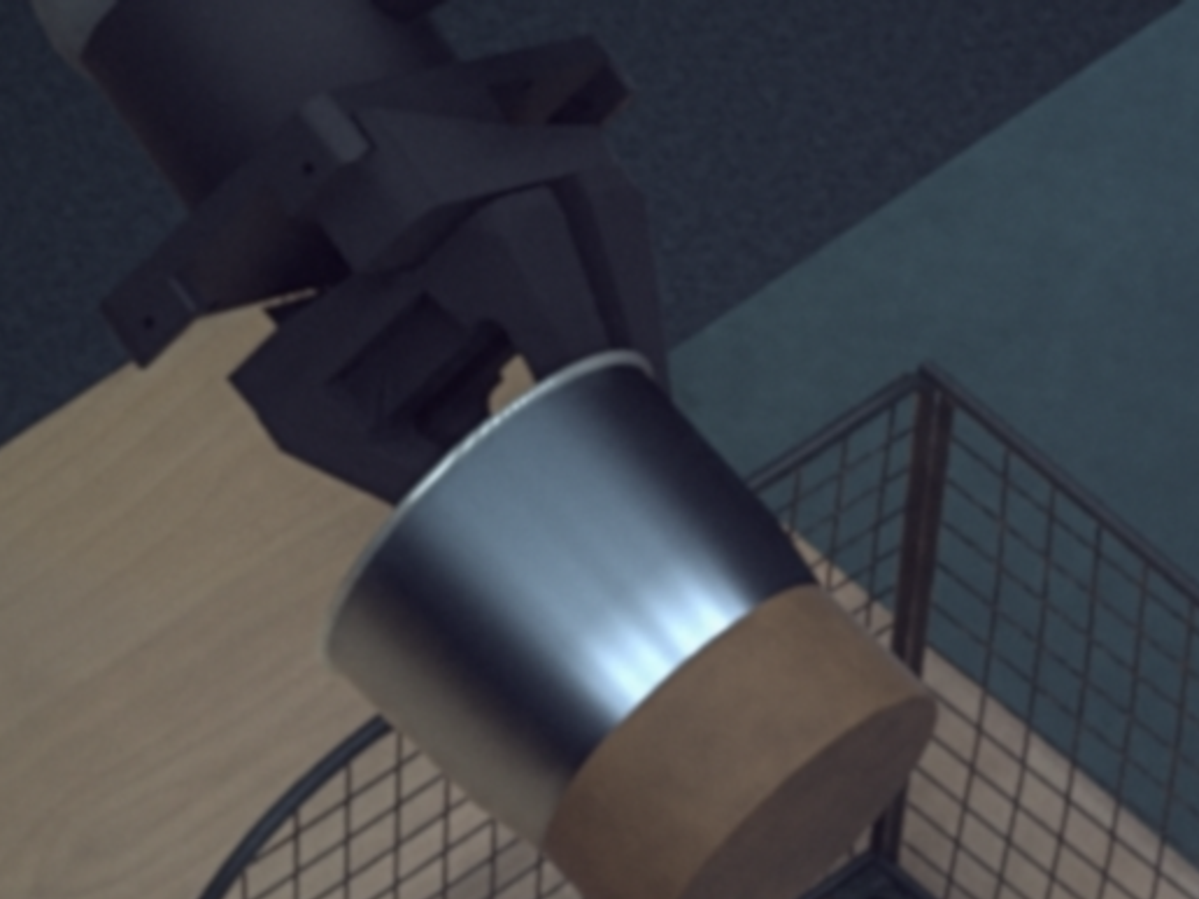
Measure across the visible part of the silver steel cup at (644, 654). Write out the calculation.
True size ≈ 7.2 cm
Edge pixels: (486, 813), (779, 520)
Size in pixels = sqrt((779 - 486)^2 + (813 - 520)^2) = 414 px
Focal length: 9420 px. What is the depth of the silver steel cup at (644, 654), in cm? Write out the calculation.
Depth = focal length * true size / size in pixels = 9420 * 7.2 / 414 = 163.8 cm
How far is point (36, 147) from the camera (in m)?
2.855
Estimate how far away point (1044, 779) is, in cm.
189.9
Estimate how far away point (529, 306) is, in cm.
166.9
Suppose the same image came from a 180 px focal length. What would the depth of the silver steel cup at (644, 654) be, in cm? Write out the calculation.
Depth = focal length * true size / size in pixels = 180 * 7.2 / 414 = 3.1 cm
